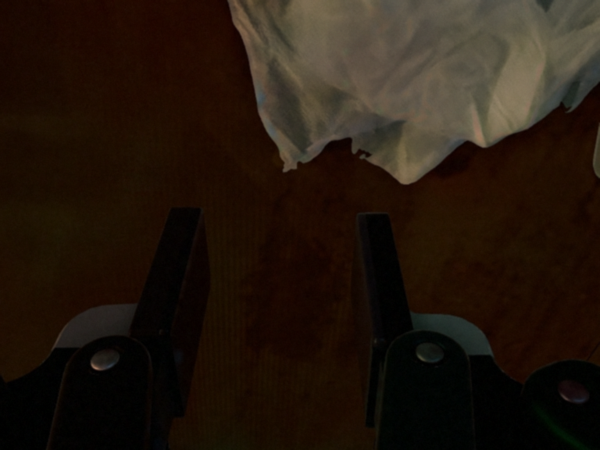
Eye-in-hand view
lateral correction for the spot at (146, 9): Left.
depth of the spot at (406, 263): 275 mm.
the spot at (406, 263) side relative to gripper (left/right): Right.
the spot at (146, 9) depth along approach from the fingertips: 97 mm.
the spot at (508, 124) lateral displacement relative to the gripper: Right: 84 mm.
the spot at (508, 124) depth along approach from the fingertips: 102 mm.
